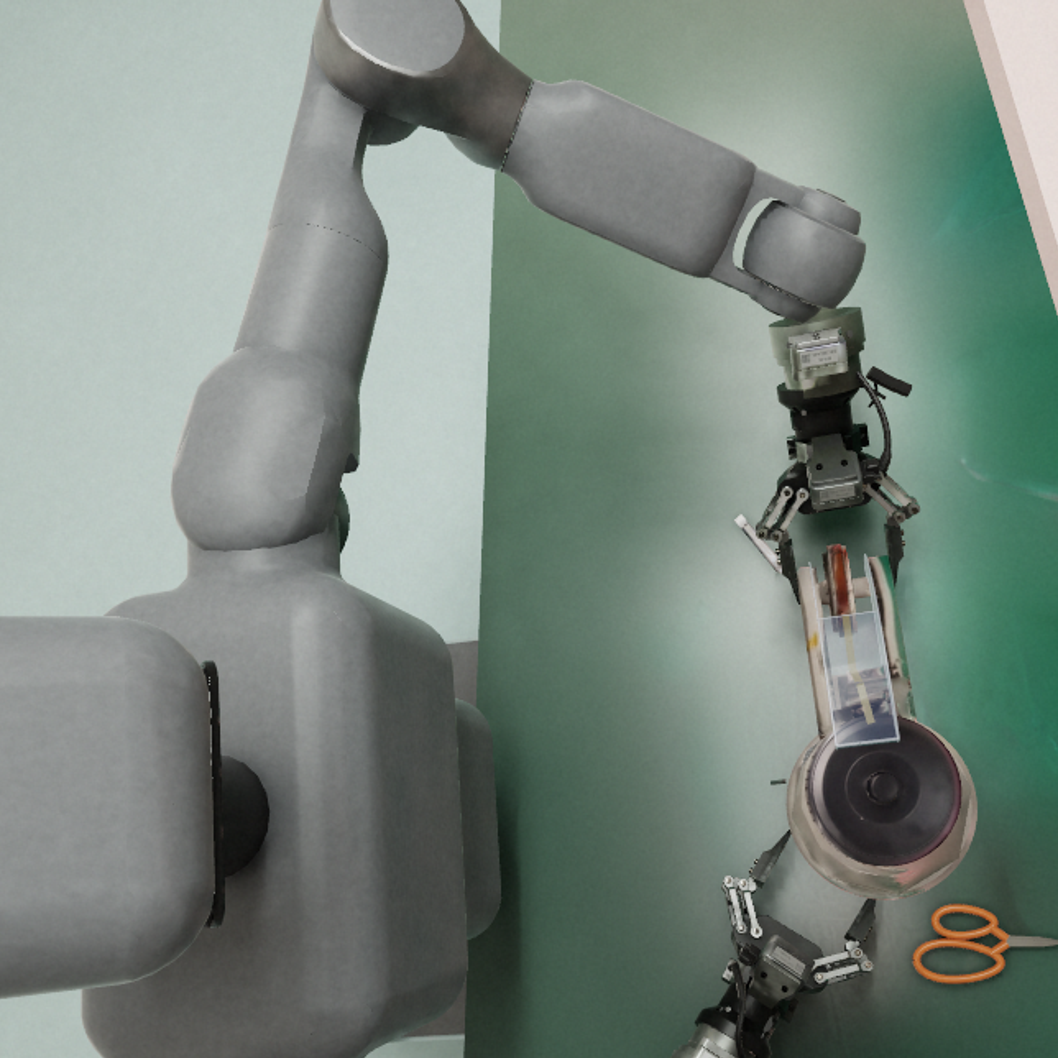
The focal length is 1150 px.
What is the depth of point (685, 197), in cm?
87.3
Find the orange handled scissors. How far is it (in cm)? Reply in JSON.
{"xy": [958, 940], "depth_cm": 105.4}
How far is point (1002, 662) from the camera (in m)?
1.092
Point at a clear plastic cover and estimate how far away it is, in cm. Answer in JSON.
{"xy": [845, 677], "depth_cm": 91.4}
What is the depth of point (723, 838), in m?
1.118
